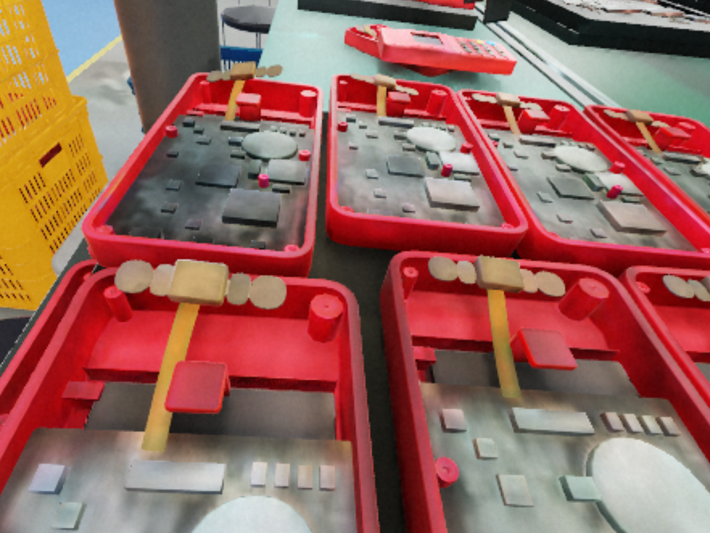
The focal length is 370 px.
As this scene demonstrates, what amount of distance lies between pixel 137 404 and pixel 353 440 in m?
0.043

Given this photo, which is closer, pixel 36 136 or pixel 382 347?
pixel 382 347

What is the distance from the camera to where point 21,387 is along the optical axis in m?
0.083

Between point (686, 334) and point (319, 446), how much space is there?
0.109 m

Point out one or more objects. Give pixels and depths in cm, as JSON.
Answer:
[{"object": "assembled terminal", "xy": [401, 44], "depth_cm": 36.9}]

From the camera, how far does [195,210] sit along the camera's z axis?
0.110 m

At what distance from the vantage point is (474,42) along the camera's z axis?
41.1cm

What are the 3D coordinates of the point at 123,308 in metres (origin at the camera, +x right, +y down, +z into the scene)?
(-0.055, 0.010, 0.079)

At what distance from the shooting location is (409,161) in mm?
151

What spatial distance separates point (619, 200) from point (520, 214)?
0.182 ft

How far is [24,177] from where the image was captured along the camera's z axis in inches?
30.67

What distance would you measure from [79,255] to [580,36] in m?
0.721

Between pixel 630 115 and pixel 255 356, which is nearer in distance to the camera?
pixel 255 356

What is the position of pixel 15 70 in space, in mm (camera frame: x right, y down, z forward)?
(-751, -422, 760)

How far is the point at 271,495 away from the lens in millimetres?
57

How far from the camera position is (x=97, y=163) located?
3.498 feet

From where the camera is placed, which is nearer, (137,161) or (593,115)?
(137,161)

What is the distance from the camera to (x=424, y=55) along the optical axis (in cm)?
37.1
